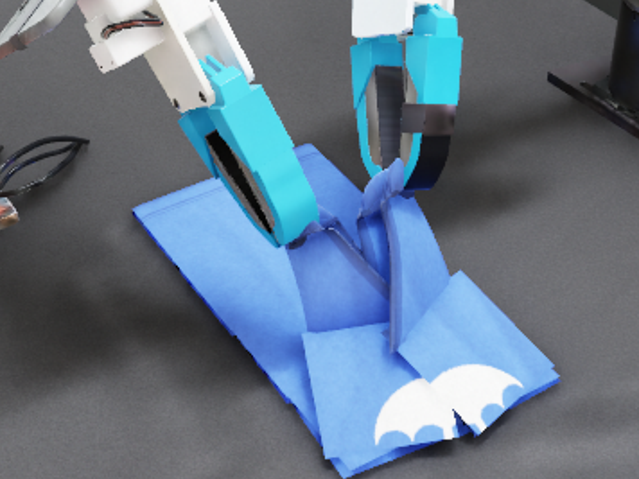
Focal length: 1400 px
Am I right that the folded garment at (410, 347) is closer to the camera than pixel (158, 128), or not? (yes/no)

yes

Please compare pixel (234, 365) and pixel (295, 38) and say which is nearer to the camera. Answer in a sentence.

Pixel (234, 365) is in front.

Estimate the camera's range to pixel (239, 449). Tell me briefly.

867 mm from the camera.

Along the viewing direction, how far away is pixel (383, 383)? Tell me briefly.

Around 874 mm.

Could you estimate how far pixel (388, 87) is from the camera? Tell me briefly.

About 920 mm.

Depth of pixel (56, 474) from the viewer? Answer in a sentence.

It's 852 mm away.

